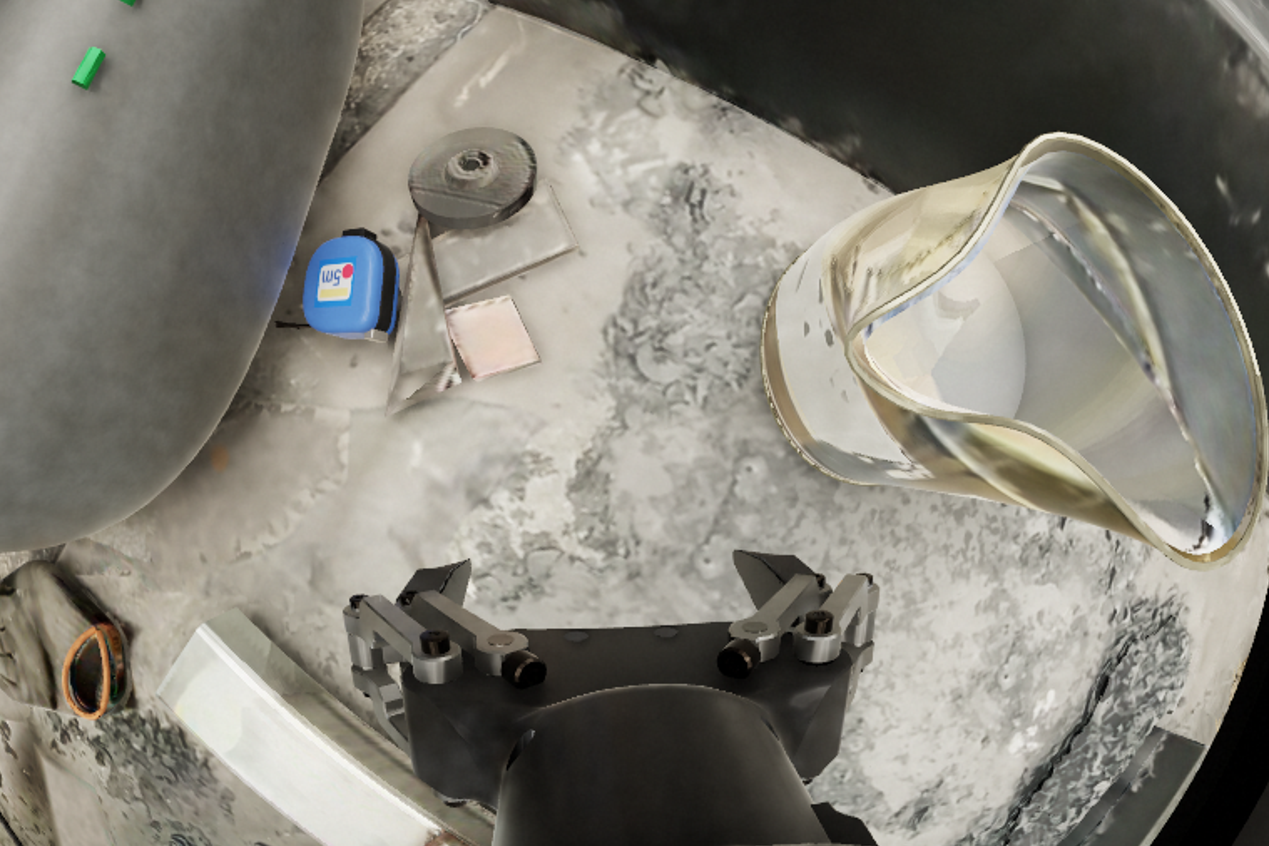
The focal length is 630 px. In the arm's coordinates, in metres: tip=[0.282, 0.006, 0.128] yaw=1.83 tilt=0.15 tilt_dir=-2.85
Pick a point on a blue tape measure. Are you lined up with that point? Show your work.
Blue tape measure: at (346, 303)
Spot straight below the gripper: (591, 518)
Error right in the image ≈ -0.140 m
Error up in the image ≈ 0.127 m
Image right, in the arm's axes = (cos(yaw), sin(yaw)) = (cos(1.83), sin(1.83)) = (-0.256, 0.967)
Image up, in the arm's axes = (-sin(yaw), cos(yaw)) = (-0.967, -0.256)
Move = error right · image right + error up · image up = -0.140 · (-0.256, 0.967) + 0.127 · (-0.967, -0.256) = (-0.087, -0.168) m
Target = tip + move = (0.282, 0.006) + (-0.087, -0.168) = (0.195, -0.162) m
Length of the move = √((-0.087)² + (-0.168)²) = 0.189 m
Lined up (within 0.02 m)? 0.189 ≥ 0.02, so no
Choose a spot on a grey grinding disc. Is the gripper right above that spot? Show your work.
Grey grinding disc: at (502, 179)
Spot straight below the gripper: (591, 518)
Error right in the image ≈ -0.050 m
Error up in the image ≈ 0.206 m
Image right, in the arm's axes = (cos(yaw), sin(yaw)) = (cos(1.83), sin(1.83)) = (-0.256, 0.967)
Image up, in the arm's axes = (-sin(yaw), cos(yaw)) = (-0.967, -0.256)
Move = error right · image right + error up · image up = -0.050 · (-0.256, 0.967) + 0.206 · (-0.967, -0.256) = (-0.186, -0.101) m
Target = tip + move = (0.282, 0.006) + (-0.186, -0.101) = (0.096, -0.095) m
Length of the move = √((-0.186)² + (-0.101)²) = 0.212 m
Lined up (within 0.02 m)? 0.212 ≥ 0.02, so no
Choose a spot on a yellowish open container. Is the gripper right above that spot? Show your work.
Yellowish open container: at (975, 350)
Spot straight below the gripper: (591, 518)
Error right in the image ≈ 0.219 m
Error up in the image ≈ 0.085 m
Image right, in the arm's axes = (cos(yaw), sin(yaw)) = (cos(1.83), sin(1.83)) = (-0.256, 0.967)
Image up, in the arm's axes = (-sin(yaw), cos(yaw)) = (-0.967, -0.256)
Move = error right · image right + error up · image up = 0.219 · (-0.256, 0.967) + 0.085 · (-0.967, -0.256) = (-0.138, 0.190) m
Target = tip + move = (0.282, 0.006) + (-0.138, 0.190) = (0.144, 0.196) m
Length of the move = √((-0.138)² + 0.190²) = 0.235 m
Lined up (within 0.02 m)? 0.235 ≥ 0.02, so no
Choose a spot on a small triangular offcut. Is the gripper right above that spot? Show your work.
Small triangular offcut: at (417, 350)
Spot straight below the gripper: (591, 518)
Error right in the image ≈ -0.099 m
Error up in the image ≈ 0.100 m
Image right, in the arm's axes = (cos(yaw), sin(yaw)) = (cos(1.83), sin(1.83)) = (-0.256, 0.967)
Image up, in the arm's axes = (-sin(yaw), cos(yaw)) = (-0.967, -0.256)
Move = error right · image right + error up · image up = -0.099 · (-0.256, 0.967) + 0.100 · (-0.967, -0.256) = (-0.071, -0.121) m
Target = tip + move = (0.282, 0.006) + (-0.071, -0.121) = (0.211, -0.115) m
Length of the move = √((-0.071)² + (-0.121)²) = 0.140 m
Lined up (within 0.02 m)? 0.140 ≥ 0.02, so no
